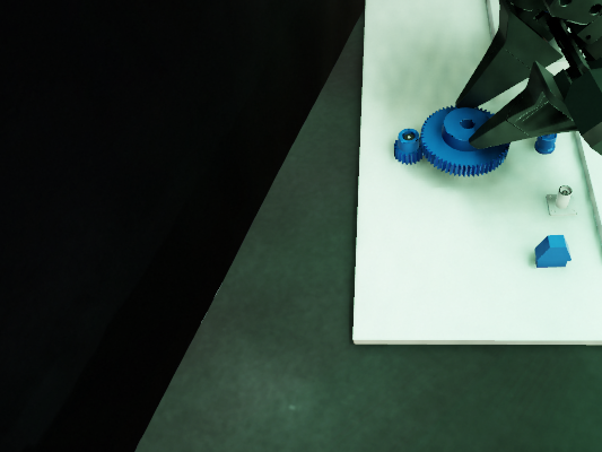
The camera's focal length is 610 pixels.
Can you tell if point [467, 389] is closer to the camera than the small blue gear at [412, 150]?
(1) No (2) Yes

(2) Yes

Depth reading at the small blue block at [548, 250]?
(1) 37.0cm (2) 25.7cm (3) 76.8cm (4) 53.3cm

(1) 37.0cm

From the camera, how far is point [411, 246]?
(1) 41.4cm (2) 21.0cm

(1) 41.4cm

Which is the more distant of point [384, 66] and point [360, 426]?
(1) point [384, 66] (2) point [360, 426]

(1) point [384, 66]

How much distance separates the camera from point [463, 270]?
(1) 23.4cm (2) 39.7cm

(2) 39.7cm

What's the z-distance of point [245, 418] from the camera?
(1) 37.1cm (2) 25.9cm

(1) 37.1cm

